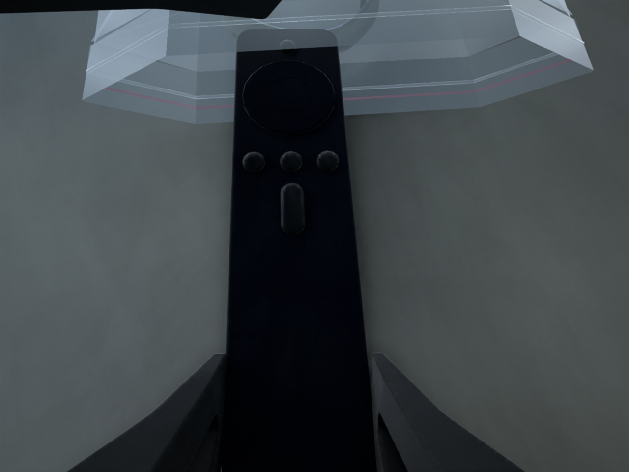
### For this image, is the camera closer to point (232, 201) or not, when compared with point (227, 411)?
No.

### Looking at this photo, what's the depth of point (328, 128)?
14.4 centimeters.

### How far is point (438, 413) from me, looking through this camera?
7.9 centimeters.

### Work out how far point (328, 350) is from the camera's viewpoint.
11.4 centimeters.

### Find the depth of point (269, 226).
12.8 centimeters.

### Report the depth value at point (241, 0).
12.9 centimeters.

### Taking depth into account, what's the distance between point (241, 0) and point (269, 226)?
6.7 centimeters.

